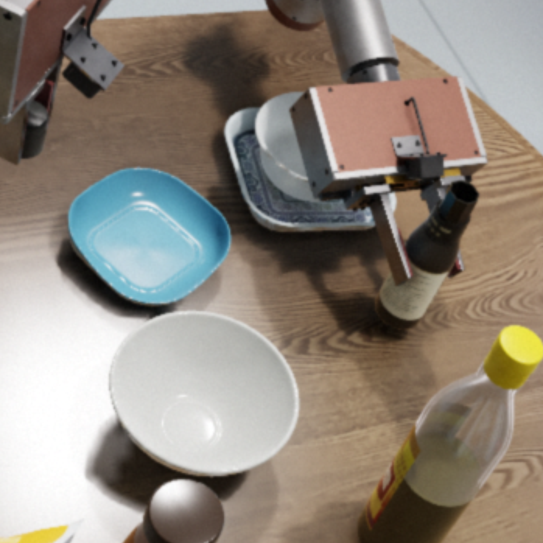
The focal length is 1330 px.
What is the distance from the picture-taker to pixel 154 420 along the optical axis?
1032mm

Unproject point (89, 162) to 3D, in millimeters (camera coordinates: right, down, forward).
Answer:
(-163, -98, 1200)

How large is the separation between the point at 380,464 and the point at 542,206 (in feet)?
1.242

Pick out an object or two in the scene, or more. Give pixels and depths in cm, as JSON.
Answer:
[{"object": "large white bowl", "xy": [229, 416], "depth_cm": 105.0}, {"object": "dark soy sauce bottle", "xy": [408, 304], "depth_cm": 111.7}, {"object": "blue square dish", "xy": [175, 254], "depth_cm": 115.1}, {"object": "yellow-capped vinegar bottle", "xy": [448, 473], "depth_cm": 90.8}]

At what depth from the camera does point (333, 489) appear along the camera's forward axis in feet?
3.435

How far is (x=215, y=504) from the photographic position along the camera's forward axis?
792 millimetres

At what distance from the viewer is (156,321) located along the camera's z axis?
1.029 m

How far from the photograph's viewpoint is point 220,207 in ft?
3.957

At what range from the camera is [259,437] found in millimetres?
1021

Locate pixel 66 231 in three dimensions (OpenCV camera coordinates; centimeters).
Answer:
(-17.5, -3.5, 114.2)

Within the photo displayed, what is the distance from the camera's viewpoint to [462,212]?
3.416 ft

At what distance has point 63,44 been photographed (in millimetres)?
798

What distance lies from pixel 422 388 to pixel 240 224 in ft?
0.723
